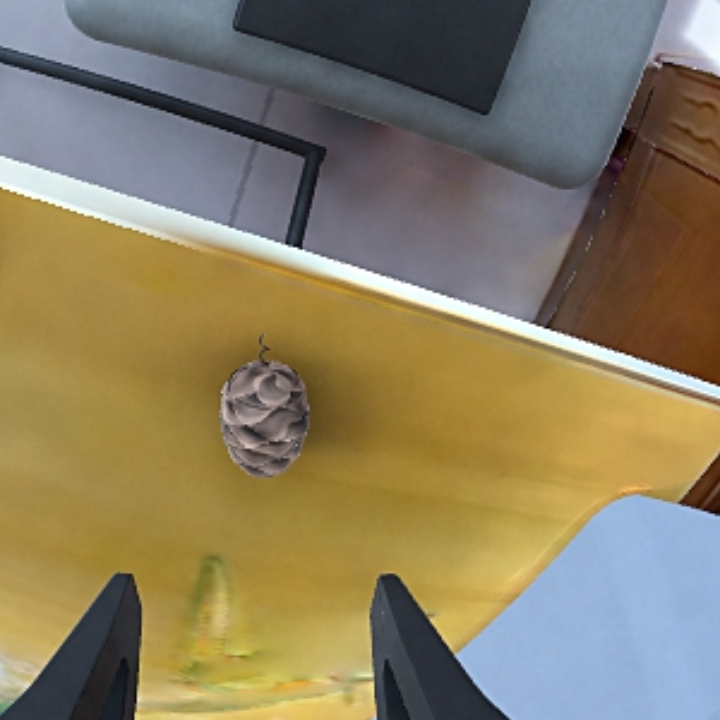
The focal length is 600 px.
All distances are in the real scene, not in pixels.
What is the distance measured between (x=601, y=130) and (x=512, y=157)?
3.17 inches

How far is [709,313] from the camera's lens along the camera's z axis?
0.461 metres

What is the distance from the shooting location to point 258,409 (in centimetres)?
12.8

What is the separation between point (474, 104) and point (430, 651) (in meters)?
0.400

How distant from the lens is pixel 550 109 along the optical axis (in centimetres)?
41.9

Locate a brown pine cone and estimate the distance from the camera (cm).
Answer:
(267,421), 12.9 cm

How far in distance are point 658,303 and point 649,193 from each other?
11.4 centimetres

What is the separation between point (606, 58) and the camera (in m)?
0.400

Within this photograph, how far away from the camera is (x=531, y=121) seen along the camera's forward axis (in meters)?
0.422

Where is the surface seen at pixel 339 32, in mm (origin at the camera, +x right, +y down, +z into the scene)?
(-8, -220, 360)

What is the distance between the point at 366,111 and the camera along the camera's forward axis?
16.42 inches

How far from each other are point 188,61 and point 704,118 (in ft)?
1.486

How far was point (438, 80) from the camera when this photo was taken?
1.276 ft

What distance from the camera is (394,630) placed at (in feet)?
0.289

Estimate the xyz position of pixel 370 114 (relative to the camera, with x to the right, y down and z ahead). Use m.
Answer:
(0.012, -0.183, 0.419)
